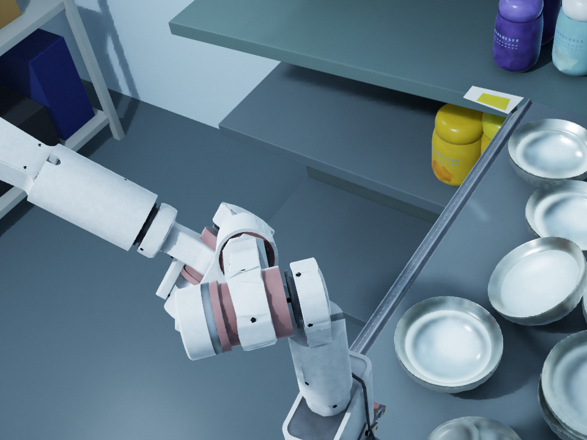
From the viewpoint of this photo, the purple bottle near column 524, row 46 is 130cm away.
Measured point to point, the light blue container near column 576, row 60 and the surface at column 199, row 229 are 148cm apart.
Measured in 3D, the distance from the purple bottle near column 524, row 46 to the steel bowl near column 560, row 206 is 42cm.
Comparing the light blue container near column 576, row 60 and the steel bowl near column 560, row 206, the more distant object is the light blue container.
